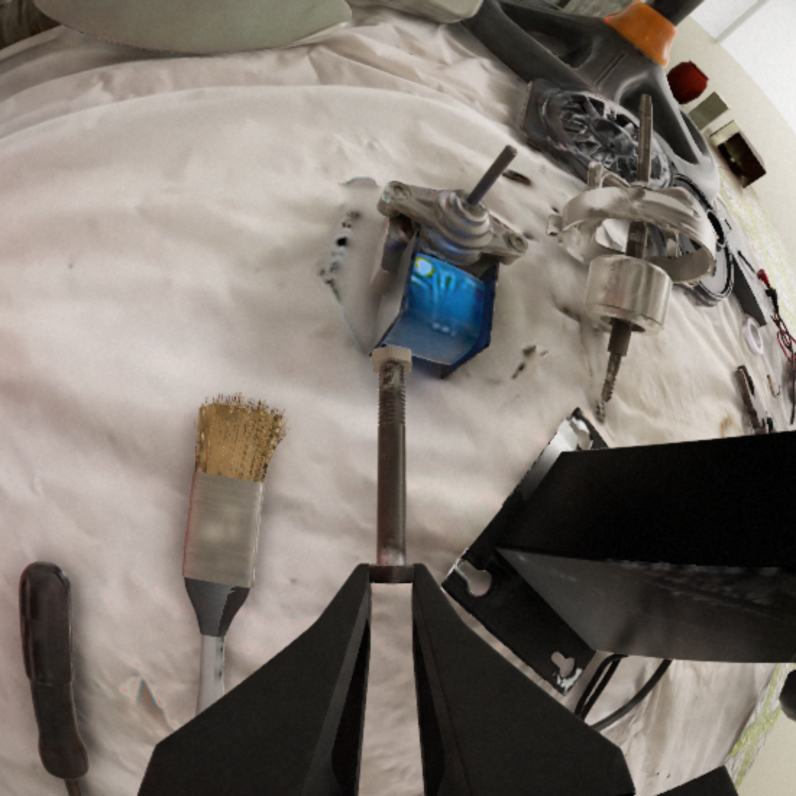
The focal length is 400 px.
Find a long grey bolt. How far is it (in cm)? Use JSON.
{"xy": [392, 569], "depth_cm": 9.4}
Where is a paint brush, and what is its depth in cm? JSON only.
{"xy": [219, 458], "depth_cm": 12.3}
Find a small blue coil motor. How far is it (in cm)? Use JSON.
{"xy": [418, 264], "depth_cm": 13.3}
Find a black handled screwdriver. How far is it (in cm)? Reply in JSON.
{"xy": [54, 685], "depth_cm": 7.7}
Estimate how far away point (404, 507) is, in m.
0.103
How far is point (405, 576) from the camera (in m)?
0.095
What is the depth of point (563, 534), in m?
0.129
